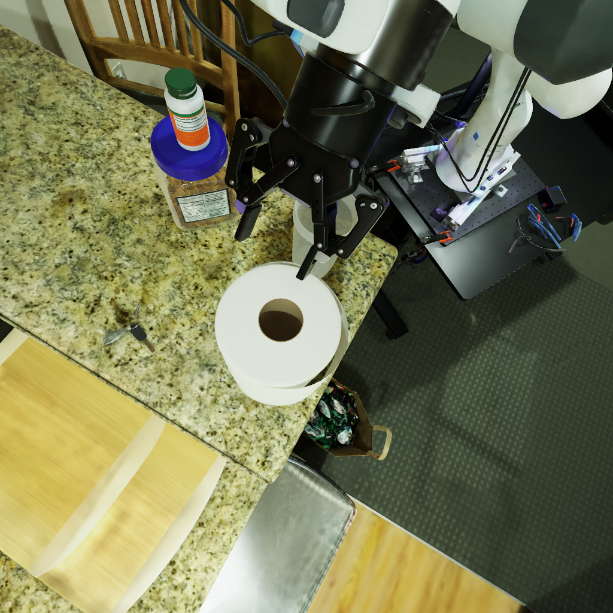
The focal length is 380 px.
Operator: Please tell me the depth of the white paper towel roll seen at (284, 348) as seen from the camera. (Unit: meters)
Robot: About 0.388 m.
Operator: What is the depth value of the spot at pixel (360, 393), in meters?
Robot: About 1.637 m.
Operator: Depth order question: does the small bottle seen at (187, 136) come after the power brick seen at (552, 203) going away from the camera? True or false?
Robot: False.
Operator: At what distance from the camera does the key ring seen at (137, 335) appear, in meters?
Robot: About 0.645 m.
